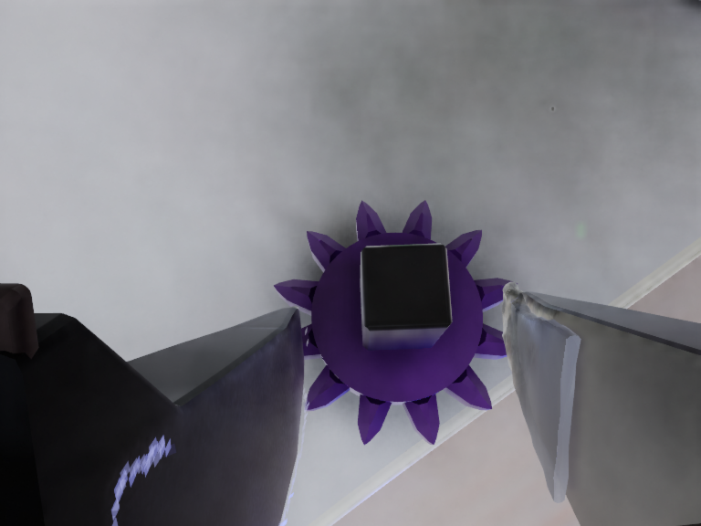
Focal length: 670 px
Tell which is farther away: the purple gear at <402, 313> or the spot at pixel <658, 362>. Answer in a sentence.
Of the purple gear at <402, 313> and the spot at pixel <658, 362>, the more distant from the viewpoint is the purple gear at <402, 313>.

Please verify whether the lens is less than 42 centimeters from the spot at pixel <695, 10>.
yes

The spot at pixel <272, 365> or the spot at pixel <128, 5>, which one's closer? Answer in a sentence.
Comparing the spot at pixel <128, 5> with the spot at pixel <272, 365>, the nearer to the camera is the spot at pixel <272, 365>.

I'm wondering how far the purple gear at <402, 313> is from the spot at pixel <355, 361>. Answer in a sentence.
Taking depth into account, the spot at pixel <355, 361> and the purple gear at <402, 313> are 2.7 centimeters apart.

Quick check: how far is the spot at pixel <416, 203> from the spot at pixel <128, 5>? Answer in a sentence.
The distance of the spot at pixel <416, 203> from the spot at pixel <128, 5> is about 9.6 centimeters.

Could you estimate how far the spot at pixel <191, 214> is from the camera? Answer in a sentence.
The spot at pixel <191, 214> has a depth from the camera of 16.9 centimeters.

